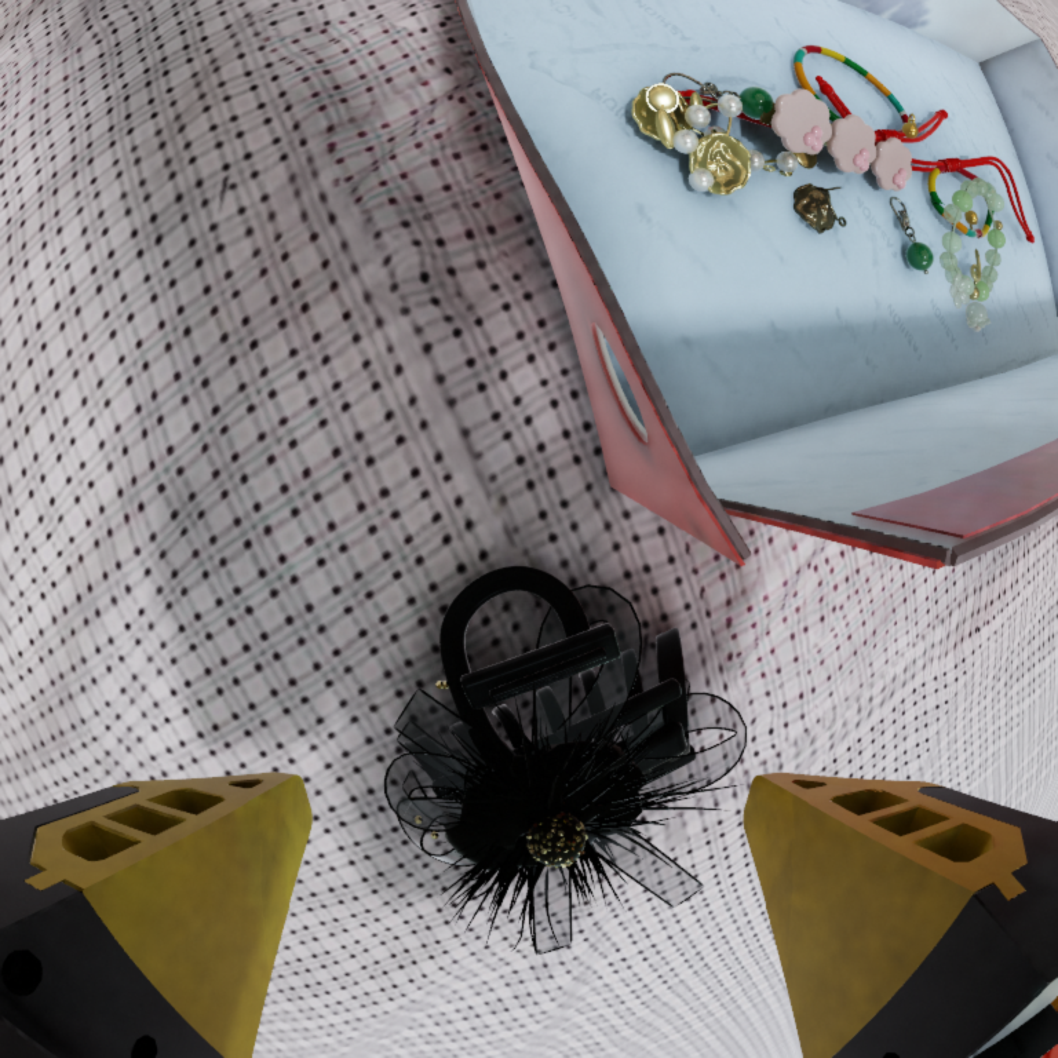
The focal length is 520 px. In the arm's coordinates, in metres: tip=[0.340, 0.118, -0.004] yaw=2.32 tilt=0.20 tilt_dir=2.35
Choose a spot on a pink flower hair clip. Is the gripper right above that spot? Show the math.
Pink flower hair clip: at (807, 119)
Where the gripper would land: (524, 802)
Gap right in the picture: about 0.077 m
Gap up in the picture: about 0.159 m
Picture right, in the arm's axes = (cos(yaw), sin(yaw)) = (cos(2.32), sin(2.32)) = (-0.681, 0.732)
Picture up, in the arm's axes = (-sin(yaw), cos(yaw)) = (-0.732, -0.681)
Move = gap right * picture right + gap up * picture up = 0.077 * (-0.681, 0.732) + 0.159 * (-0.732, -0.681) = (-0.169, -0.052) m
Target = tip + move = (0.340, 0.118) + (-0.169, -0.052) = (0.171, 0.066) m
Length of the move = sqrt((-0.169)^2 + (-0.052)^2) = 0.177 m
Lined up (within 0.02 m)? 0.177 >= 0.02, so no
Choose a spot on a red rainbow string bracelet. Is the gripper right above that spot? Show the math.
Red rainbow string bracelet: at (947, 167)
Where the gripper would land: (524, 802)
Gap right in the picture: about 0.163 m
Gap up in the picture: about 0.181 m
Picture right, in the arm's axes = (cos(yaw), sin(yaw)) = (cos(2.32), sin(2.32)) = (-0.681, 0.732)
Picture up, in the arm's axes = (-sin(yaw), cos(yaw)) = (-0.732, -0.681)
Move = gap right * picture right + gap up * picture up = 0.163 * (-0.681, 0.732) + 0.181 * (-0.732, -0.681) = (-0.243, -0.004) m
Target = tip + move = (0.340, 0.118) + (-0.243, -0.004) = (0.097, 0.114) m
Length of the move = sqrt((-0.243)^2 + (-0.004)^2) = 0.243 m
Lined up (within 0.02 m)? 0.243 >= 0.02, so no
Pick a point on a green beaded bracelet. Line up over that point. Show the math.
Green beaded bracelet: at (977, 321)
Where the gripper would land: (524, 802)
Gap right in the picture: about 0.174 m
Gap up in the picture: about 0.122 m
Picture right, in the arm's axes = (cos(yaw), sin(yaw)) = (cos(2.32), sin(2.32)) = (-0.681, 0.732)
Picture up, in the arm's axes = (-sin(yaw), cos(yaw)) = (-0.732, -0.681)
Move = gap right * picture right + gap up * picture up = 0.174 * (-0.681, 0.732) + 0.122 * (-0.732, -0.681) = (-0.208, 0.044) m
Target = tip + move = (0.340, 0.118) + (-0.208, 0.044) = (0.132, 0.162) m
Length of the move = sqrt((-0.208)^2 + 0.044^2) = 0.213 m
Lined up before the move (within 0.02 m)? 0.213 >= 0.02, so no
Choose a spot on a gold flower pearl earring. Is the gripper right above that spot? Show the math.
Gold flower pearl earring: at (721, 159)
Where the gripper would land: (524, 802)
Gap right in the picture: about 0.055 m
Gap up in the picture: about 0.144 m
Picture right, in the arm's axes = (cos(yaw), sin(yaw)) = (cos(2.32), sin(2.32)) = (-0.681, 0.732)
Picture up, in the arm's axes = (-sin(yaw), cos(yaw)) = (-0.732, -0.681)
Move = gap right * picture right + gap up * picture up = 0.055 * (-0.681, 0.732) + 0.144 * (-0.732, -0.681) = (-0.143, -0.058) m
Target = tip + move = (0.340, 0.118) + (-0.143, -0.058) = (0.197, 0.060) m
Length of the move = sqrt((-0.143)^2 + (-0.058)^2) = 0.154 m
Lined up (within 0.02 m)? 0.154 >= 0.02, so no
